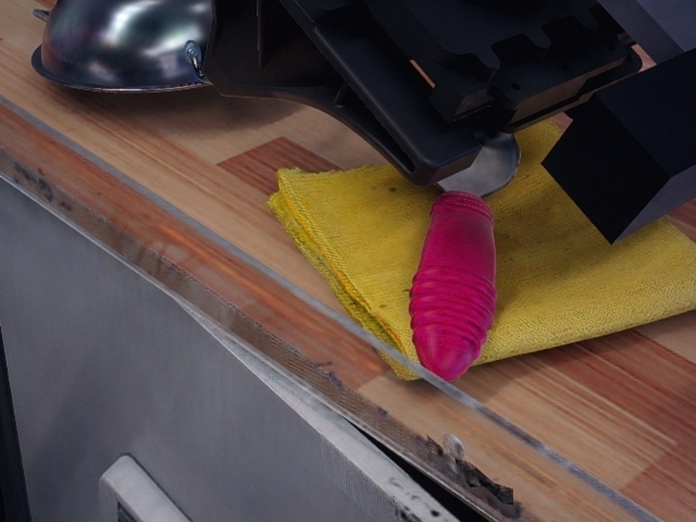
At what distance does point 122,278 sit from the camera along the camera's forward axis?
40.9 centimetres

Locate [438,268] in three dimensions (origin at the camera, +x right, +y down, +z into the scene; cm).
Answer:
(2.4, 0.2, 33.7)

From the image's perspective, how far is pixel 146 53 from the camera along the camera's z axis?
427 mm

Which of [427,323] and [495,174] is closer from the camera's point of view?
[427,323]

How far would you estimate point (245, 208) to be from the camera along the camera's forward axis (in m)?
0.401

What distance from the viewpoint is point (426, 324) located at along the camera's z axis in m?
0.323

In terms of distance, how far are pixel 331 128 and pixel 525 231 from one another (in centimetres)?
9.5

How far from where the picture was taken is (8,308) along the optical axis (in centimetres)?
51.7

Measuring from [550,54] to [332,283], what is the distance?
0.293ft

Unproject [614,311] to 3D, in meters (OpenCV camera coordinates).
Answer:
(0.072, 0.014, 0.344)

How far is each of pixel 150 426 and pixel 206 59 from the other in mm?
125

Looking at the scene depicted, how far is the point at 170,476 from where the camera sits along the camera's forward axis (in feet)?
1.419

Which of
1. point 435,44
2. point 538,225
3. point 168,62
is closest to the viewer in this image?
point 435,44

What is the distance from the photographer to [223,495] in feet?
1.314

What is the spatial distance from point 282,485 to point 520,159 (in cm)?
13.6

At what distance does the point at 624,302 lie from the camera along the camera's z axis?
1.138ft

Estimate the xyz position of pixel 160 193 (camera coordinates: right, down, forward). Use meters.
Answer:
(-0.060, -0.022, 0.407)

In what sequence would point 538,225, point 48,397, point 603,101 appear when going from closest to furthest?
1. point 603,101
2. point 538,225
3. point 48,397

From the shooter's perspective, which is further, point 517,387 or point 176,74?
point 176,74

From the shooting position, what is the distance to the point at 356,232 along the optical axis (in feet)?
1.239

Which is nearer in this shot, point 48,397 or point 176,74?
point 176,74

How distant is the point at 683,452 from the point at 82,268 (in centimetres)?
21.6

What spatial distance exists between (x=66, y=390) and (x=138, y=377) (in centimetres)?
7.7
